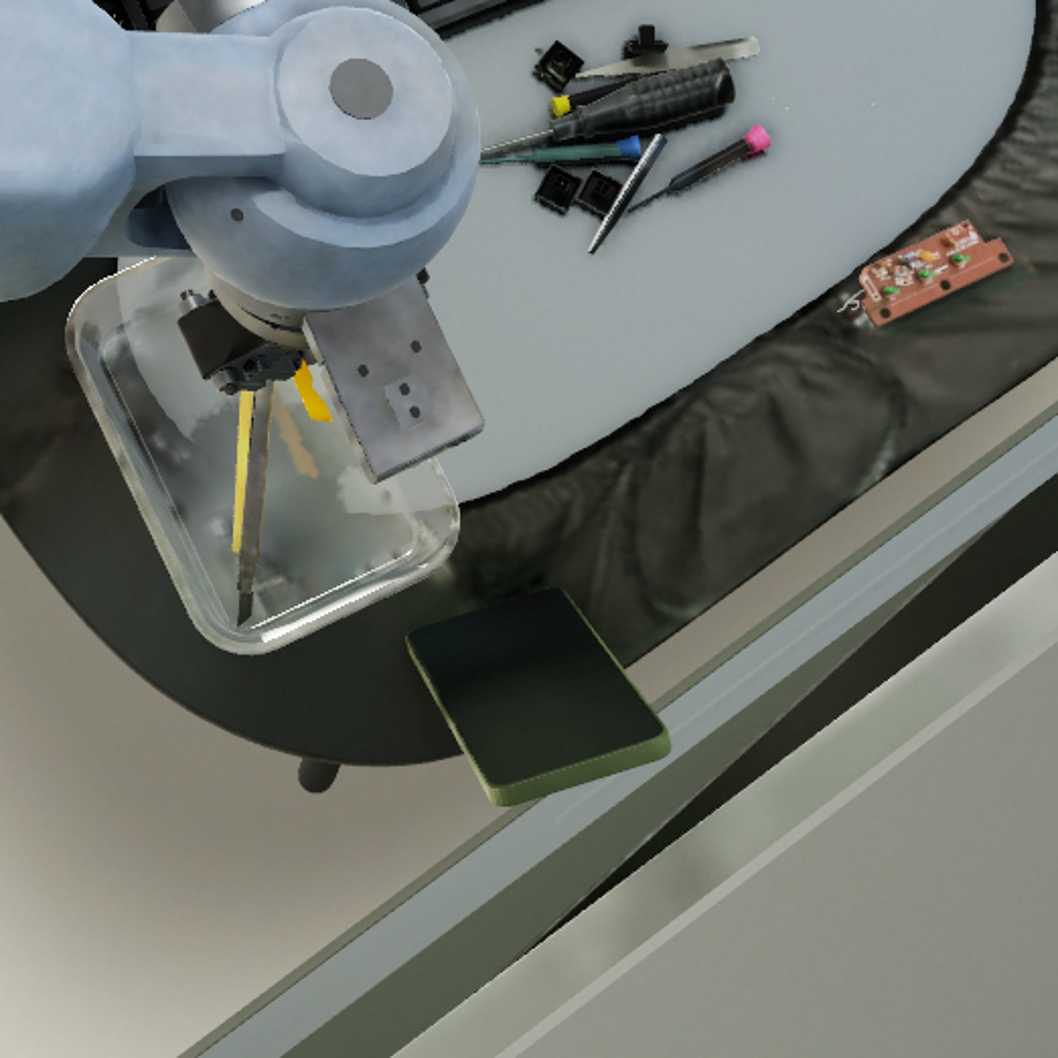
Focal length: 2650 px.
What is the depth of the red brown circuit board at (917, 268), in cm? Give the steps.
True size ≈ 2.7 cm
Opposite edges: (907, 247), (933, 301)
Apparent size = √((933 - 907)² + (301 - 247)²) = 60 px
Depth = focal length × true size / apparent size = 2650 × 2.7 / 60 = 119.3 cm
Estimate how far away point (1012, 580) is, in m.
1.169
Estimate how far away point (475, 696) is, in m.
1.051
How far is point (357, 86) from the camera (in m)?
0.758
